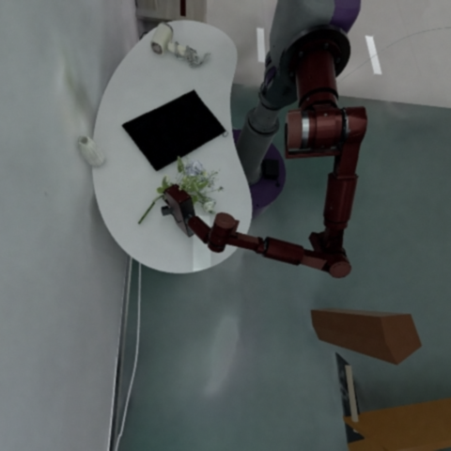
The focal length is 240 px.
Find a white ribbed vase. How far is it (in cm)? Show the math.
Pixel: (93, 153)
Opposite edges: (80, 136), (100, 165)
Span in pixels = sqrt((100 - 80)^2 + (165 - 136)^2) = 35 px
True span: about 11.9 cm
Depth = focal length * true span / span in pixels = 240 * 11.9 / 35 = 81.6 cm
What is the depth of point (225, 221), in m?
0.629
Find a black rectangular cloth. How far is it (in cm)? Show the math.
Pixel: (161, 137)
Opposite edges: (138, 148), (211, 111)
Span in pixels = sqrt((211 - 138)^2 + (148 - 111)^2) = 82 px
True span: about 35.0 cm
Depth = focal length * true span / span in pixels = 240 * 35.0 / 82 = 102.4 cm
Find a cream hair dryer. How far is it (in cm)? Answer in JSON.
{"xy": [163, 43], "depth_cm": 105.1}
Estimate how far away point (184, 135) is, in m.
0.994
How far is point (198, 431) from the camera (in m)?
1.346
